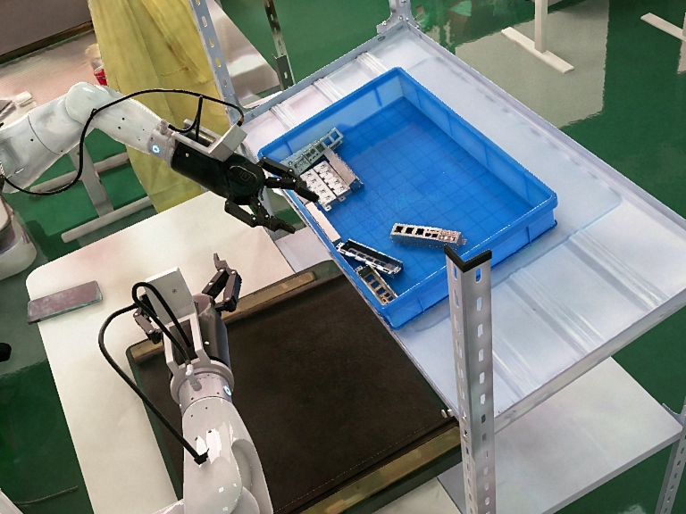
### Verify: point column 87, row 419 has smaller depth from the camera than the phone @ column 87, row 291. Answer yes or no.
Yes.

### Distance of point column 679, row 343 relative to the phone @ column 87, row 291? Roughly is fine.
About 166 centimetres.

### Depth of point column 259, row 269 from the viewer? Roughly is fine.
About 190 centimetres.

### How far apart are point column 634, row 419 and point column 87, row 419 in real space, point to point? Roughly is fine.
About 112 centimetres.

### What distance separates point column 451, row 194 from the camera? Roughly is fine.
About 147 centimetres.

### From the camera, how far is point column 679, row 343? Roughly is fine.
About 232 centimetres.

